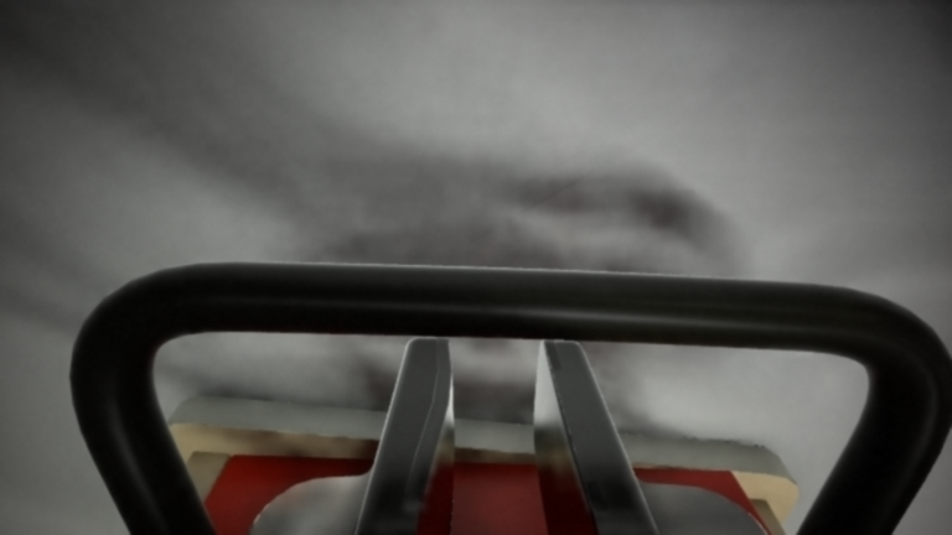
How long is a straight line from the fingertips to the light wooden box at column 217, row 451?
7.1 cm

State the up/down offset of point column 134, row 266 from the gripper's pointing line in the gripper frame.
up: 1.2 cm

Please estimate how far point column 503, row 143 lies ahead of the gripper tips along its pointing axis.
2.1 cm

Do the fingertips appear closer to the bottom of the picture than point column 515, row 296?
yes

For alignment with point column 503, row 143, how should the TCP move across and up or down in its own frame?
right: 0.1 cm, then up: 3.6 cm

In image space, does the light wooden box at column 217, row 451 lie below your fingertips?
yes

